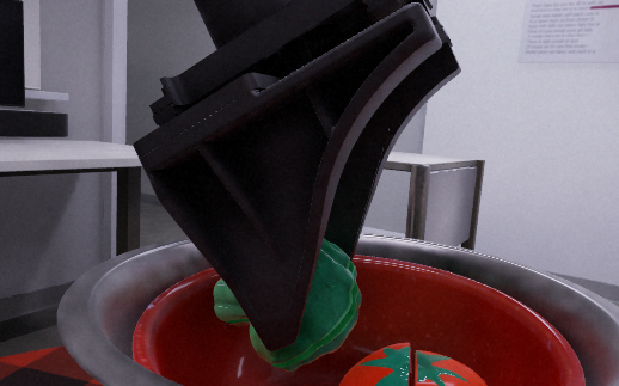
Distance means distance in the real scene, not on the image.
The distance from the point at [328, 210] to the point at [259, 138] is 3 centimeters.
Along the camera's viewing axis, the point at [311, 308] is 18 centimeters out.
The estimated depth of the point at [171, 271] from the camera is 23 centimeters.
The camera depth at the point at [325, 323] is 19 centimeters.
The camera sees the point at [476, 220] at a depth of 138 centimeters.
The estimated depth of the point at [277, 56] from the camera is 18 centimeters.
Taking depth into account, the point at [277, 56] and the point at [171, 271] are 11 centimeters apart.
